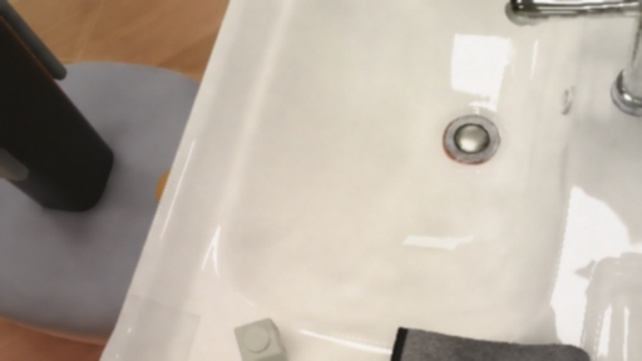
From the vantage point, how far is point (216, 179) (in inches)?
27.31

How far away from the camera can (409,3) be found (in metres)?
0.87

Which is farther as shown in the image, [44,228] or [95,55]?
[95,55]

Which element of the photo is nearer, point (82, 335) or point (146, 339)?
point (146, 339)

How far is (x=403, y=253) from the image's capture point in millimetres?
753

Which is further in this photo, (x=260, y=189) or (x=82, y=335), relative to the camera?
(x=82, y=335)

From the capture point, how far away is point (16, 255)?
4.417 feet

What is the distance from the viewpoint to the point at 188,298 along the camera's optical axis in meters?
0.65

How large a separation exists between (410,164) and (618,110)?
23.0 centimetres

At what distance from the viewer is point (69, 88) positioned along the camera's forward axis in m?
1.48

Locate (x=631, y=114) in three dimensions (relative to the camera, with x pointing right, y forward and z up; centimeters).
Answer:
(28.0, 66.0, 5.9)

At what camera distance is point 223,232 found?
0.68 metres

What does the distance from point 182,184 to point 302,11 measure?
245 millimetres

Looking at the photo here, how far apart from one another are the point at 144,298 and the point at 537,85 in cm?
48.2

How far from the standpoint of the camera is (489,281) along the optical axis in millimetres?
712

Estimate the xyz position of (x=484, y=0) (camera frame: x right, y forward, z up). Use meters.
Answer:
(0.193, 0.861, 0.212)

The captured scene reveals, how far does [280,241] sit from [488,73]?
32.2 centimetres
